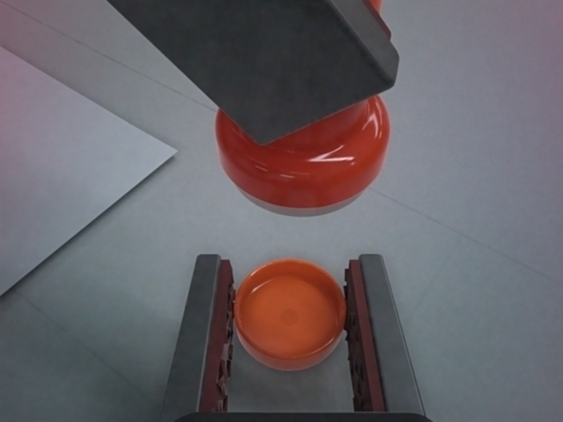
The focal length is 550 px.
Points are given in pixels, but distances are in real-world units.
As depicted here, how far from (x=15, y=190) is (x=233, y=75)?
0.14 metres

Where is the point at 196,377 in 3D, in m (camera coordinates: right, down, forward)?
(-0.015, 0.029, 0.096)

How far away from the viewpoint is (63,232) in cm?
16.1

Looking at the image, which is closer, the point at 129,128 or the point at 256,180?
the point at 256,180

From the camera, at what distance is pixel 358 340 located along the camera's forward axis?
0.345 ft

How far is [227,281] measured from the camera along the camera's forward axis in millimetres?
117

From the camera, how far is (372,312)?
0.11m

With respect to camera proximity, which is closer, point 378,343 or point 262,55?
point 262,55

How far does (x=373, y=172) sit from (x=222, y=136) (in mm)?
22

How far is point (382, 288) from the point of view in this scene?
11.4 centimetres

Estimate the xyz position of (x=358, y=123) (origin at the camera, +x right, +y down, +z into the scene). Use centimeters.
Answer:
(1.0, -1.2, 7.4)

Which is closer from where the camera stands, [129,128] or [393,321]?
[393,321]

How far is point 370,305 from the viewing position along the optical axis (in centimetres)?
11.0

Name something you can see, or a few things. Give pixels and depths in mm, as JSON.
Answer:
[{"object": "orange cap", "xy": [298, 311], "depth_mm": 128}]

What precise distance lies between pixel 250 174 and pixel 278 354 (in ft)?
0.20

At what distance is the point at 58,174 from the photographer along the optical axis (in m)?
0.18

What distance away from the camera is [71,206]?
16.8 cm

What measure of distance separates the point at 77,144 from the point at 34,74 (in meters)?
0.04
